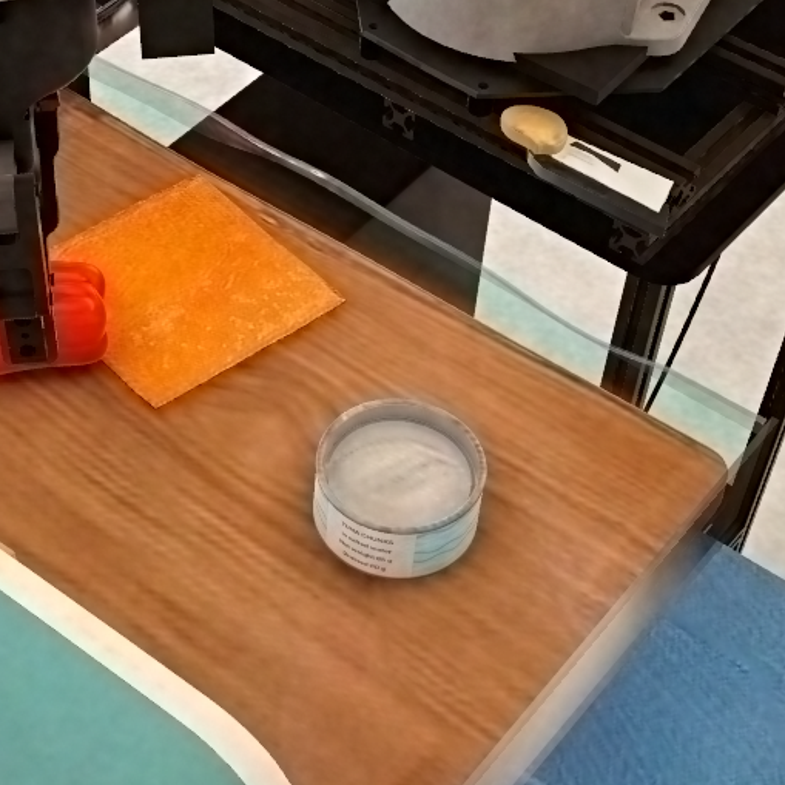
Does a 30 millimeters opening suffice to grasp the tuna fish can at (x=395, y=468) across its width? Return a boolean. false
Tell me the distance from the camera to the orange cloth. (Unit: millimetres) 774 millimeters
